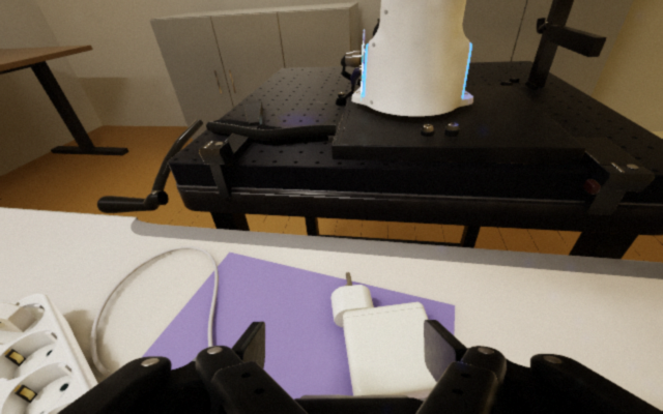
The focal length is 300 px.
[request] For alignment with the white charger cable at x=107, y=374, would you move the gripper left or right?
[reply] Left, judging by the image.
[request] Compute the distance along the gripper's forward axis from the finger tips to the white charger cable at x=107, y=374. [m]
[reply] Roughly 0.095m ahead of the tips.
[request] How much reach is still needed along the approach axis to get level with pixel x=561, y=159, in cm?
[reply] 19.6cm along the approach axis.
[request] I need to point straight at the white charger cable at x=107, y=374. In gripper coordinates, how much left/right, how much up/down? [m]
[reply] It's 0.190m to the left and 0.067m down in the gripper's frame.
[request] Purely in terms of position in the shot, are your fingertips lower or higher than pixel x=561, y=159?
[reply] The fingertips are lower in the shot.
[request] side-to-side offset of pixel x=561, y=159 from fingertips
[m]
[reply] Probably 0.268m to the right.
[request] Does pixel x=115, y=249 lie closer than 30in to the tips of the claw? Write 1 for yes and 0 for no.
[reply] 1
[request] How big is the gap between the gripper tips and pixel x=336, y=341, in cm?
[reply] It measures 12.2cm.
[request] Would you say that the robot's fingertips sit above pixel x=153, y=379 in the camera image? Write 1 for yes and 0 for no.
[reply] 1.
